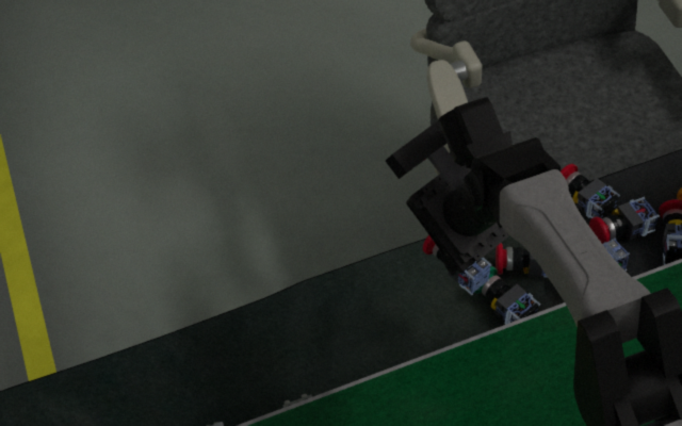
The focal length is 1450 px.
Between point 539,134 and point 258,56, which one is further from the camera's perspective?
point 258,56

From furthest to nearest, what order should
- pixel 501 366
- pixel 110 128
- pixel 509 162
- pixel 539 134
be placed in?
pixel 110 128, pixel 539 134, pixel 501 366, pixel 509 162

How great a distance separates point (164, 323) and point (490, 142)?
1.33 m

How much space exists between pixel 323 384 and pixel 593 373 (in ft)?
1.67

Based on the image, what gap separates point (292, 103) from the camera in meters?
3.03

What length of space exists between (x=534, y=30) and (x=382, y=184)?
0.59 meters

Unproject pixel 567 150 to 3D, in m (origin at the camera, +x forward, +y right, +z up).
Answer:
(2.294, 0.359, 0.099)

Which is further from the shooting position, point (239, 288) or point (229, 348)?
point (239, 288)

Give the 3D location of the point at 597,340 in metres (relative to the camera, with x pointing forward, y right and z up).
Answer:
(1.253, 0.222, -0.110)

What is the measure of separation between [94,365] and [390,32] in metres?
1.58

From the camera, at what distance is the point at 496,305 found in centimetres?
174.8

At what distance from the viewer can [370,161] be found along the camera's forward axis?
2.92 metres

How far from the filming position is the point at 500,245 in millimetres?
1784

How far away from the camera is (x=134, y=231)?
9.288ft

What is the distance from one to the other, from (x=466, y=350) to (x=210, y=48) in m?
1.64

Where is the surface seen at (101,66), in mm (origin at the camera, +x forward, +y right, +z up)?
(3125, -517, 317)

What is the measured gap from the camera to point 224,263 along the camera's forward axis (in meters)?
2.77

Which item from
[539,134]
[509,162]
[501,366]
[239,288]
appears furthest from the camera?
[239,288]

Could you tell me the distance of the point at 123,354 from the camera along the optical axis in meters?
1.75

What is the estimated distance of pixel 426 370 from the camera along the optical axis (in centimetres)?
164.1

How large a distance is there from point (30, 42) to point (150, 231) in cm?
62.7

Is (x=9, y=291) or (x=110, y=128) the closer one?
(x=9, y=291)

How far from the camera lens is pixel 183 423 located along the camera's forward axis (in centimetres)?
168.7
